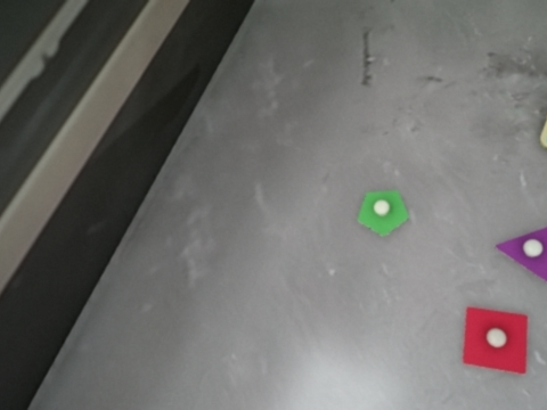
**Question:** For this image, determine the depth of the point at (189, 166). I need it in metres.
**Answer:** 0.506 m.

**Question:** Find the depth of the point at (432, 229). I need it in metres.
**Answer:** 0.412 m.

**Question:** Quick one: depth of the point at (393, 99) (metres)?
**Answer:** 0.471 m.

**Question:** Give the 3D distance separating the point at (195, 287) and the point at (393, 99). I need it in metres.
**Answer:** 0.254 m.

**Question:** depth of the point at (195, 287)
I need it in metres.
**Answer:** 0.451 m.

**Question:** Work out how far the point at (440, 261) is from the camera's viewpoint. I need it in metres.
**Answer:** 0.400 m.

